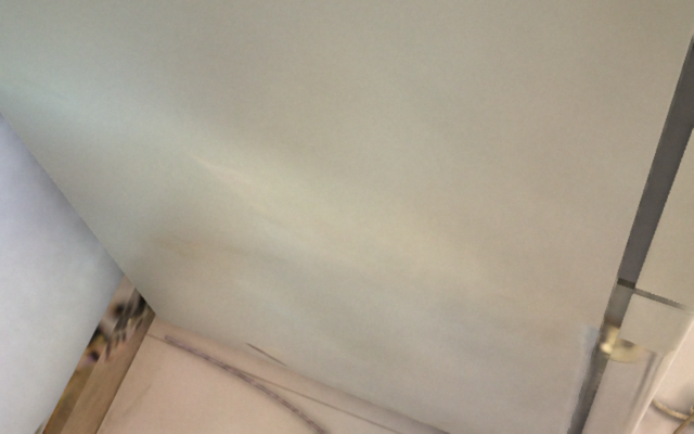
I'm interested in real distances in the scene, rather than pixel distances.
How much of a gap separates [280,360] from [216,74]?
0.713 m

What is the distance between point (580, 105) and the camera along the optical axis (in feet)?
1.885

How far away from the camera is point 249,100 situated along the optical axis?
2.406 feet

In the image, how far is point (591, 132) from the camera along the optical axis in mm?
594

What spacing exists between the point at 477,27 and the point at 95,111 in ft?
1.325

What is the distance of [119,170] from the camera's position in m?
0.974

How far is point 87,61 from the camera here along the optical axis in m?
0.786

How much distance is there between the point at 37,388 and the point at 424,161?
0.714 metres

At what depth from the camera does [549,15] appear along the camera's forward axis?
51.6 cm

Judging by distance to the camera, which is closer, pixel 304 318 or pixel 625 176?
pixel 625 176

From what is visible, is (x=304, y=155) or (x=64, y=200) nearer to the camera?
(x=304, y=155)

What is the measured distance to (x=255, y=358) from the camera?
143.7cm

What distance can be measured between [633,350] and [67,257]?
2.076 feet

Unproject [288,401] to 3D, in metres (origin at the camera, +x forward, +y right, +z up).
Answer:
(1.411, -0.070, -0.224)

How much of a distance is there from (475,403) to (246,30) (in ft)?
2.095

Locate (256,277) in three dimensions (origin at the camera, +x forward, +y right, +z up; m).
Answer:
(1.097, -0.085, -0.057)

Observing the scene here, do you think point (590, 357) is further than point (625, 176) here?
Yes

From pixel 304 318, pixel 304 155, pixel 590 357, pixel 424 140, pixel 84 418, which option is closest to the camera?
pixel 424 140

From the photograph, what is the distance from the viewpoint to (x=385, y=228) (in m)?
0.840

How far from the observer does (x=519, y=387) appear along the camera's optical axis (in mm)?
1069

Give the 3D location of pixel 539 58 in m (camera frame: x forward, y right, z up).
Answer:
(0.551, 0.091, 0.075)

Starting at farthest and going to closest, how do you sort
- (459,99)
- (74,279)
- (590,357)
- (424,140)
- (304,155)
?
(74,279), (590,357), (304,155), (424,140), (459,99)

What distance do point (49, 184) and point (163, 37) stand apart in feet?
1.579
